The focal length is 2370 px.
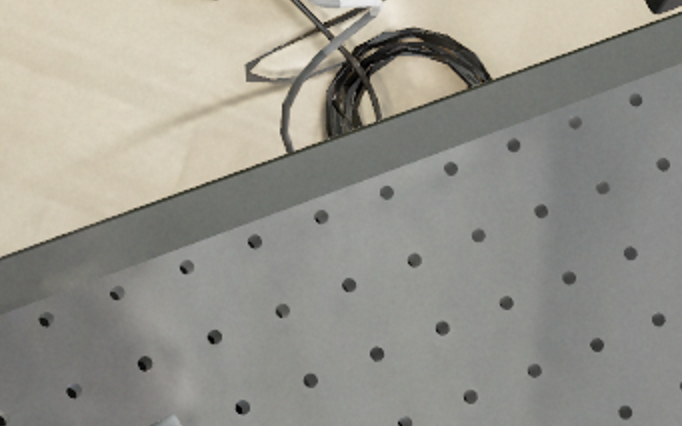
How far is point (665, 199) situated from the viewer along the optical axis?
1.00 meters

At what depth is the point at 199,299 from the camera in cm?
94.5

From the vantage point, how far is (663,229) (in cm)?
100.1

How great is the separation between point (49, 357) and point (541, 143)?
22.7 centimetres

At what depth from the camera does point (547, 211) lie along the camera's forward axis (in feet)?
3.25

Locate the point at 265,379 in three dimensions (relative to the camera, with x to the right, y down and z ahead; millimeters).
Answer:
(-30, 66, 945)

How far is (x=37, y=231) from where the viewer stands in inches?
69.92

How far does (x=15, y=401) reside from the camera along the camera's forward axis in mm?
919

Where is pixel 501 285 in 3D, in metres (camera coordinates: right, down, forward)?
(0.066, 0.030, 0.978)

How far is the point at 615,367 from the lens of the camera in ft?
3.23

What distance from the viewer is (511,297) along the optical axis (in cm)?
97.8

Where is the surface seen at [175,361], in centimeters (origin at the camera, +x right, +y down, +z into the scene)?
(-6.5, 5.8, 93.7)

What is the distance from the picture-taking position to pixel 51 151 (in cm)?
179.1
